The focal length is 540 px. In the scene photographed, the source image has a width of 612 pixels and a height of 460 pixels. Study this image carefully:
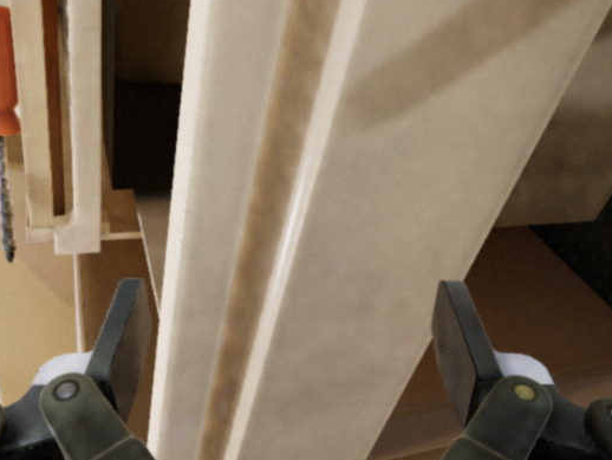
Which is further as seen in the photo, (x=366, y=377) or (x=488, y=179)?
(x=366, y=377)

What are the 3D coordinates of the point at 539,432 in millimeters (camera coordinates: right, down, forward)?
(48, 41, 114)

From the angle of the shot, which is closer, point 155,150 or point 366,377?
point 366,377

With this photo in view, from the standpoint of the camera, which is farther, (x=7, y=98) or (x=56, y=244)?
(x=56, y=244)

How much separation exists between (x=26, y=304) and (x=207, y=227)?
3.238 feet

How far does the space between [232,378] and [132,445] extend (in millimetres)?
156

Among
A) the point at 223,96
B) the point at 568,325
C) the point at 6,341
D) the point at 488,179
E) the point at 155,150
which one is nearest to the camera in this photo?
the point at 223,96

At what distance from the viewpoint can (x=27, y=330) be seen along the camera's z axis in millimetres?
1061

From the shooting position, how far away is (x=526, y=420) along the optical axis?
114mm

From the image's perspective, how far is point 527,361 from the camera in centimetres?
13.5

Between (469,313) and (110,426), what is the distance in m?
0.092

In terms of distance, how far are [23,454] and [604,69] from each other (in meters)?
0.575

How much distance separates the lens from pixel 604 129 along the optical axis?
0.584 metres

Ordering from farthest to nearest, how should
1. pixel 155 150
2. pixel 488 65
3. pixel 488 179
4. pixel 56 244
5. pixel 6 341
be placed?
1. pixel 6 341
2. pixel 155 150
3. pixel 56 244
4. pixel 488 179
5. pixel 488 65

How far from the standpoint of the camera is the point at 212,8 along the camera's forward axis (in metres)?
0.136

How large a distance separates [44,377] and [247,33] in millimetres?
101

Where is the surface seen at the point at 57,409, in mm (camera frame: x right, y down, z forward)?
(-53, 38, 112)

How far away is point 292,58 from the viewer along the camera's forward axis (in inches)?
6.37

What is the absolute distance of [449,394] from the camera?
0.148 m

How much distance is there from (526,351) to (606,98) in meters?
0.274

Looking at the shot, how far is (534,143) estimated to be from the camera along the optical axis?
215 mm

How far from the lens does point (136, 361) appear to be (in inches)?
5.70

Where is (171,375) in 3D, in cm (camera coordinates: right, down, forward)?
(-5.6, 6.1, 22.4)
